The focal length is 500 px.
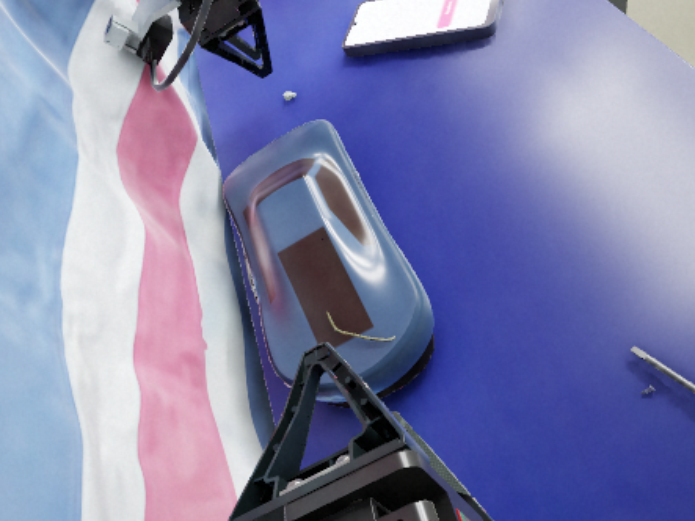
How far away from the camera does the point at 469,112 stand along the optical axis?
1.505ft

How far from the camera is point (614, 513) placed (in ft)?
0.89

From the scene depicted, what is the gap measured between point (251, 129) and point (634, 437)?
47.2cm

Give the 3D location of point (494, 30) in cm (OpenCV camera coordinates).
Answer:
(14.2, -22.1, 49.2)

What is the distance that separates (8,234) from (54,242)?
3.6 centimetres

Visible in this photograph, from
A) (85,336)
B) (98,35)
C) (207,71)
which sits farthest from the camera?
(207,71)

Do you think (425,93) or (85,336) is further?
(425,93)

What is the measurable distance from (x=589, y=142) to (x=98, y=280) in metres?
0.37

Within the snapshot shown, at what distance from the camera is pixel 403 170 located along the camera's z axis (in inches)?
17.91

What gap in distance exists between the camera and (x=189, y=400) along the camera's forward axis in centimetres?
34.9

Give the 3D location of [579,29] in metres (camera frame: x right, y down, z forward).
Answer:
(0.207, -0.206, 0.457)

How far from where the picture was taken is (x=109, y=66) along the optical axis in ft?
1.54

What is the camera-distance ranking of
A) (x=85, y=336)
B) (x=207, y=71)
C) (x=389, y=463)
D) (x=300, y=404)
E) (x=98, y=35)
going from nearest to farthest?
1. (x=389, y=463)
2. (x=300, y=404)
3. (x=85, y=336)
4. (x=98, y=35)
5. (x=207, y=71)

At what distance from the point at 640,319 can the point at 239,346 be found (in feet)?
1.04

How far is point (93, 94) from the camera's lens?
17.60 inches

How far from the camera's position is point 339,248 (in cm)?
34.5

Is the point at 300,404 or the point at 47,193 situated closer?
the point at 300,404

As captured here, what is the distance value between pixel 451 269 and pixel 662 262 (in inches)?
5.47

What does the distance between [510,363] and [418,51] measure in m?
0.35

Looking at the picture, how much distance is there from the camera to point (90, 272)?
1.041 ft

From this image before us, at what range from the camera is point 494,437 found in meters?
0.31

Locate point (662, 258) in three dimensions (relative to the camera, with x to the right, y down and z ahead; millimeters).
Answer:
(206, -1, 330)
